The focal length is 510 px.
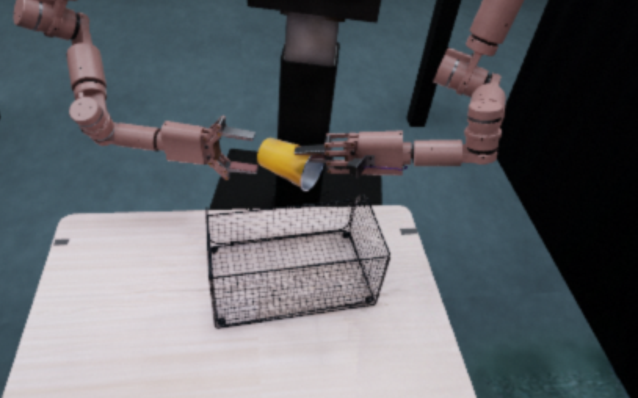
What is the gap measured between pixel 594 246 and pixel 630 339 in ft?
1.081

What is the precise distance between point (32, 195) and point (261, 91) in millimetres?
1232

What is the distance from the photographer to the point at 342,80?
9.534 ft

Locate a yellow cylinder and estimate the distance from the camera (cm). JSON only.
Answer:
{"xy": [267, 155], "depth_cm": 99.1}

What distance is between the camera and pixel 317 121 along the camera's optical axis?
1.335m

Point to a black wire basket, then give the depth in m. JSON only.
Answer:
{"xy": [251, 322], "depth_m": 0.965}

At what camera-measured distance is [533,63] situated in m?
2.168

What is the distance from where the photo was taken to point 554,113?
6.634 ft

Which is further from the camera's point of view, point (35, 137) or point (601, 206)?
point (35, 137)

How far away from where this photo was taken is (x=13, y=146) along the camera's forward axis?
2248 mm

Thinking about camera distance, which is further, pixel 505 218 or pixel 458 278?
pixel 505 218

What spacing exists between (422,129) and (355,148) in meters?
1.786

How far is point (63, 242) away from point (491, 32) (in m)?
0.984

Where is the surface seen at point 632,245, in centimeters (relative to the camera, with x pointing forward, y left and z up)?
(161.7, -100.9, -14.8)

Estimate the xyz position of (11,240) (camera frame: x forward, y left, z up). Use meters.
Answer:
(1.877, 1.133, -0.153)

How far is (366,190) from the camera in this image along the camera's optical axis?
1775 mm

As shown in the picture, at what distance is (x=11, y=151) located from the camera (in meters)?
2.225

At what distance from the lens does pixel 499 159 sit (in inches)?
97.27

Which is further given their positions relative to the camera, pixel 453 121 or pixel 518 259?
pixel 453 121
